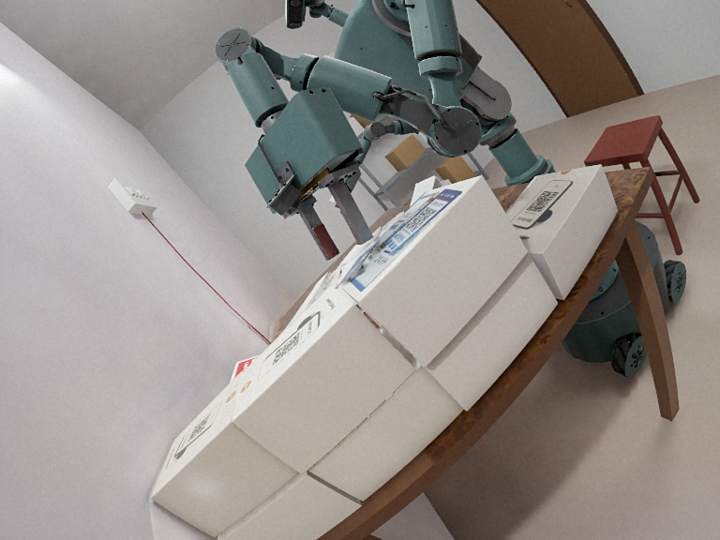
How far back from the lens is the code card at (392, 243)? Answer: about 331 mm
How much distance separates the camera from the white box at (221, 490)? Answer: about 278 mm
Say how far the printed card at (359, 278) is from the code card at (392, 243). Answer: about 48 mm
